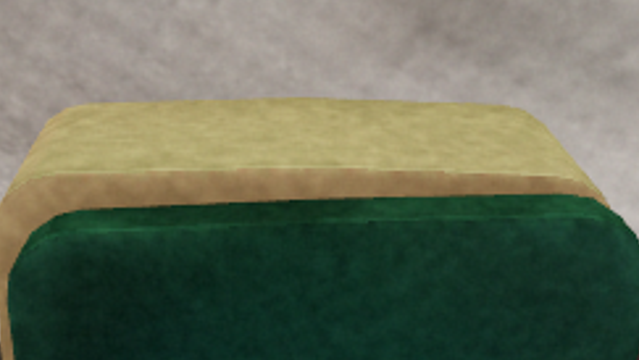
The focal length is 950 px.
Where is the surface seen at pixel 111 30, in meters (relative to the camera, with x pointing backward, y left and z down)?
(-0.206, 0.046, -0.033)

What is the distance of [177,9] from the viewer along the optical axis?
0.198 m

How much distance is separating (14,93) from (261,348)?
14.9cm

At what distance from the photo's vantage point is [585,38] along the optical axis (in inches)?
7.25

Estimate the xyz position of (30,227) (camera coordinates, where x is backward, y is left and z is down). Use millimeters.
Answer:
(-100, 31, 5)

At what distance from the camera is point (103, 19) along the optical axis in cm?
20.4

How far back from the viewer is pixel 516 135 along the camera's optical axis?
0.371ft

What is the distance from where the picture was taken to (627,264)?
9.9 centimetres

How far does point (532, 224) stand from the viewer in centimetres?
9.7

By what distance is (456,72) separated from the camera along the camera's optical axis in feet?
0.642

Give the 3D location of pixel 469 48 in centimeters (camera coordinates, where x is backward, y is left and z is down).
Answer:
(-19.1, -3.0, -2.6)

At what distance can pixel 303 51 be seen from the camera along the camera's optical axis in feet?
0.654

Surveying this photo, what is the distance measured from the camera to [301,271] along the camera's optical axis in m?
0.097
